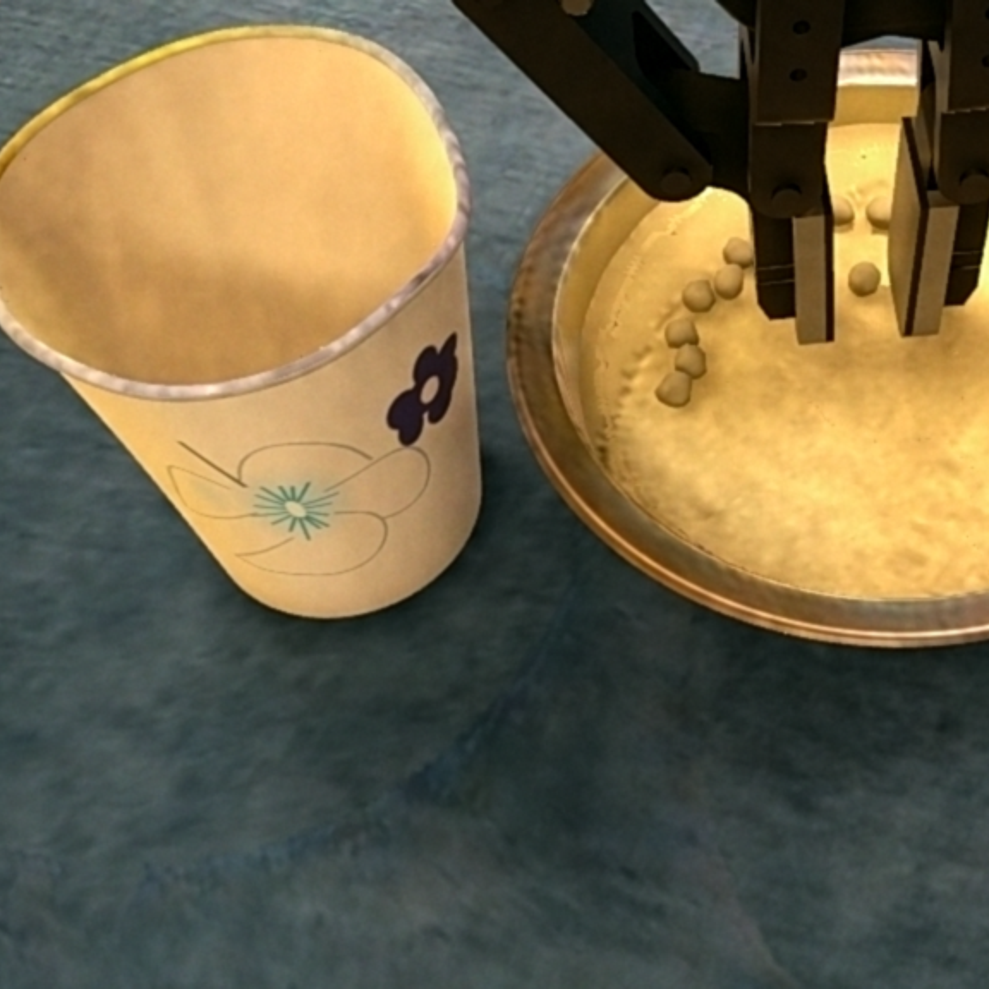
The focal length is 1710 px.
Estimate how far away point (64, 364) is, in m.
0.246
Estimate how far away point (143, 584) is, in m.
0.326
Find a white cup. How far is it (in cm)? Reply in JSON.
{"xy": [321, 191], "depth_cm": 30.8}
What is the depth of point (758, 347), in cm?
32.9
